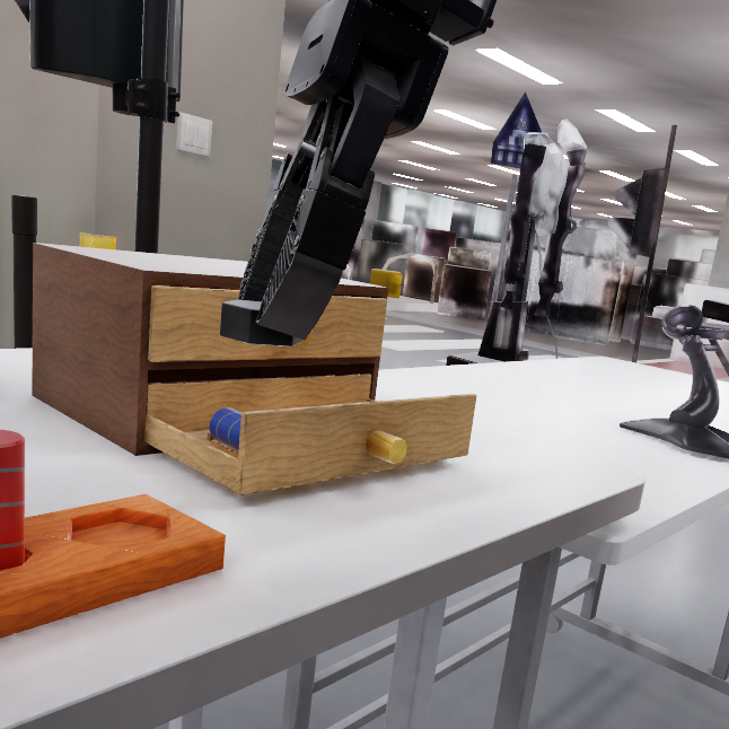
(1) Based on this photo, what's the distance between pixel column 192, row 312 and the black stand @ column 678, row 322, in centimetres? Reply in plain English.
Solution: In the real scene, pixel column 192, row 312 and the black stand @ column 678, row 322 are separated by 73.2 cm, point to point.
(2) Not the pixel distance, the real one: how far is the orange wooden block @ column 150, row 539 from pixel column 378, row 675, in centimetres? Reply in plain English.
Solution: Going straight from the orange wooden block @ column 150, row 539 to pixel column 378, row 675 covers 138.4 cm.
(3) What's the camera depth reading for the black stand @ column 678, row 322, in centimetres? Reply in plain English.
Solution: The black stand @ column 678, row 322 lies at roughly 100.7 cm from the camera.
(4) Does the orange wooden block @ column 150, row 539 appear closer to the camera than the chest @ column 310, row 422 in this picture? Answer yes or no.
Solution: yes
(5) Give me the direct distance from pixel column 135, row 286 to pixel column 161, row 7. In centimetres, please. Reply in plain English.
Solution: The direct distance between pixel column 135, row 286 and pixel column 161, row 7 works out to 146.6 cm.
